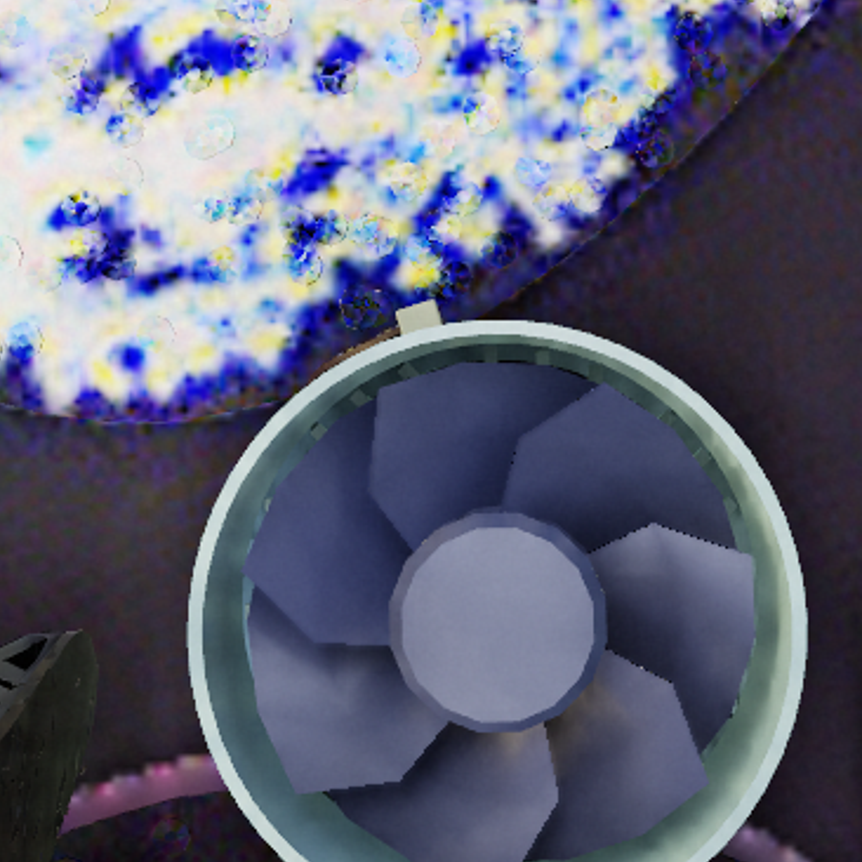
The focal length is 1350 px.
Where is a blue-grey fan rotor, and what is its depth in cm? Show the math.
Pixel: (429, 644)
Opposite edges: (259, 711), (729, 524)
Apparent span = sqrt((729 - 259)**2 + (711 - 524)**2) = 506 px
True span ~ 5.7 cm
Distance = focal length * true span / apparent span = 1350 * 5.7 / 506 = 15.2 cm
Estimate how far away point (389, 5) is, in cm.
16.0
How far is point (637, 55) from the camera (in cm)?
16.2
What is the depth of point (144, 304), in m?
0.162
